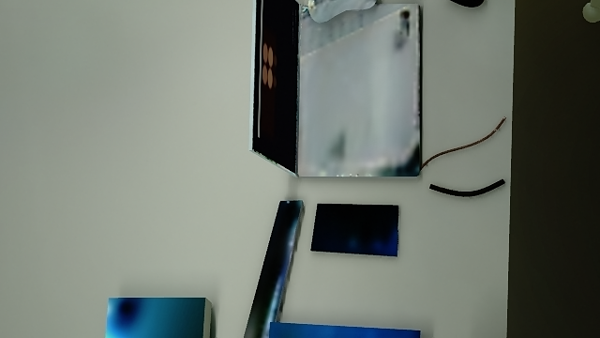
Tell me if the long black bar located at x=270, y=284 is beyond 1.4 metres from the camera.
Yes
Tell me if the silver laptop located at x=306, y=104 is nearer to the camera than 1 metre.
No
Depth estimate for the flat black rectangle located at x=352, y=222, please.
Around 2.91 metres
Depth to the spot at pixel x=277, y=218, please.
Around 2.91 metres
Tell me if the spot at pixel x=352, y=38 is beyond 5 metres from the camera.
No
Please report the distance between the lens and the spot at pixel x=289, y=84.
Around 2.92 metres
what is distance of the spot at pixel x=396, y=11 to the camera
Around 2.99 metres
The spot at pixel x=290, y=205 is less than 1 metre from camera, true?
No
